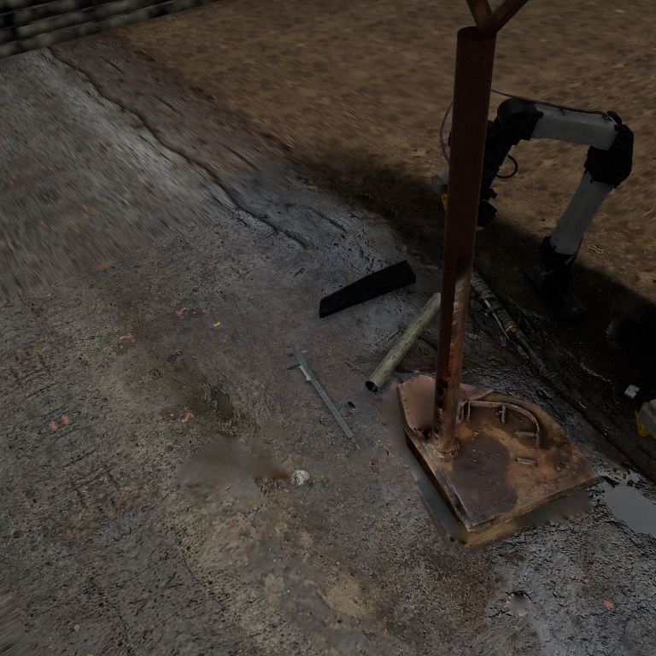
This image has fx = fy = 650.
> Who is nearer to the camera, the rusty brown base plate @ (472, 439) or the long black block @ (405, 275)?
The rusty brown base plate.
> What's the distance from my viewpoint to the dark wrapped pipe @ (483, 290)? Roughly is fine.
1.7 m.
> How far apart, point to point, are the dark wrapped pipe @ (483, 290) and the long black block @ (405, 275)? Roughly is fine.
0.2 m.
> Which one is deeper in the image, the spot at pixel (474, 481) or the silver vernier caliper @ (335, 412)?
The silver vernier caliper @ (335, 412).
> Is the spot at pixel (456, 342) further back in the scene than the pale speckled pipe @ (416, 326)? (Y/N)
N.
